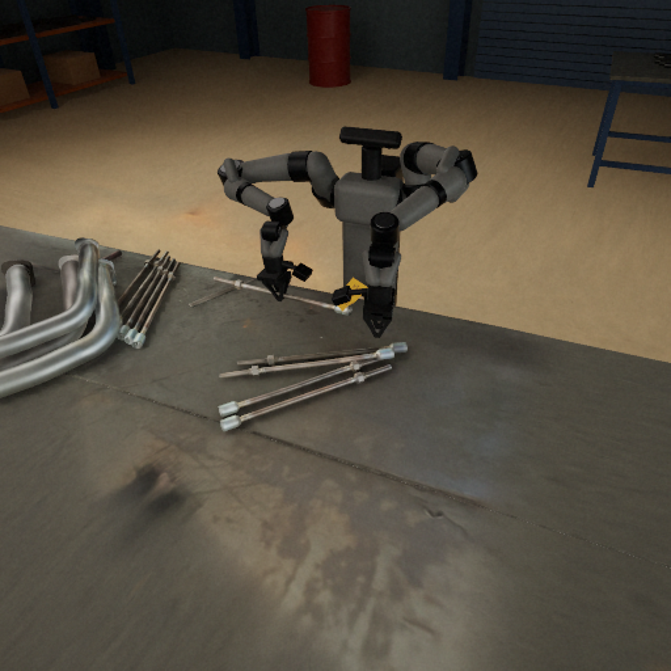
Seen from the camera, which is farther off, the metal tube seen at (344, 308) or point (447, 503)? Tell me briefly. It's the metal tube seen at (344, 308).
Seen from the camera, which is farther off, point (465, 565) or point (85, 370)? Tell me briefly. Point (85, 370) is deeper.
how far the metal tube seen at (344, 308) from point (383, 634)
In centimeters, please. Tell me briefly. Around 81.6 centimetres, point to point.
Give the depth of point (110, 506) relative to the camera. In centimeters, please. Tell me briefly. Around 110.1 centimetres.
